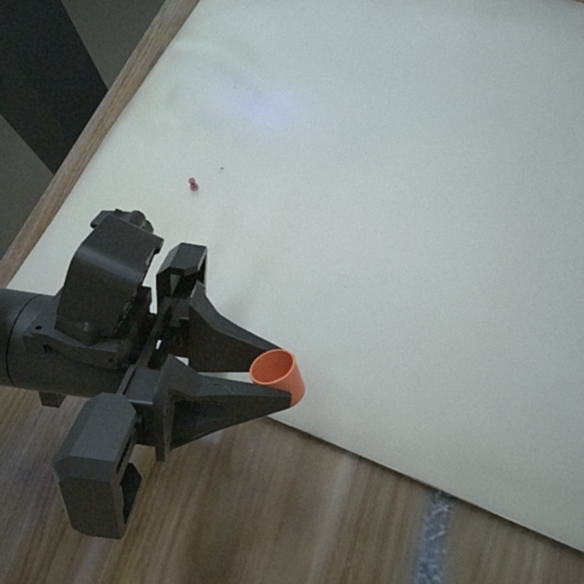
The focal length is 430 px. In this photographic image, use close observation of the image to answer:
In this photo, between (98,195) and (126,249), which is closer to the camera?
(126,249)

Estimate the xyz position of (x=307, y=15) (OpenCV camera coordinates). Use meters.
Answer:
(0.019, -0.352, 0.552)

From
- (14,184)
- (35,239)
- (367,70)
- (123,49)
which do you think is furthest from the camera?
(123,49)

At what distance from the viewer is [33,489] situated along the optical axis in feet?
1.227

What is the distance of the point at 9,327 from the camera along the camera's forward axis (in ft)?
0.773

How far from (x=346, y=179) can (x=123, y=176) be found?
0.788 feet

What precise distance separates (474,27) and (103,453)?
613mm

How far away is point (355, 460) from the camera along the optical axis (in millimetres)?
377

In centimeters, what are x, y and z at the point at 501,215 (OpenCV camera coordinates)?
(21.5, -7.8, 44.5)

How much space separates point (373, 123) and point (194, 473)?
405mm

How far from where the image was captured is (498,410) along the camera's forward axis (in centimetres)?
37.7

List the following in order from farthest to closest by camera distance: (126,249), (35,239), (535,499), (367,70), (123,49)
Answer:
(123,49)
(367,70)
(35,239)
(535,499)
(126,249)

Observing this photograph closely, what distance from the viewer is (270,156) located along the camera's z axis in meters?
0.475

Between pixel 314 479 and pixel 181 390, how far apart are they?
0.201m

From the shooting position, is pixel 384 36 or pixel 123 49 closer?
pixel 384 36

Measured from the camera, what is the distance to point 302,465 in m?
0.376

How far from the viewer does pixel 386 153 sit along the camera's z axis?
0.475m

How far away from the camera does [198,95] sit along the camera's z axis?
510 millimetres

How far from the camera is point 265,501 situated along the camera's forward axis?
0.367 m

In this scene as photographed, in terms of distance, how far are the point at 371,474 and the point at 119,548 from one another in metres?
0.218

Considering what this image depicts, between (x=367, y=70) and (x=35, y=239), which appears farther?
(x=367, y=70)

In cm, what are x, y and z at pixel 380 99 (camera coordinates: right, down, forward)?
(10.2, -22.3, 50.2)

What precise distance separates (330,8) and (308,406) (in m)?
0.495
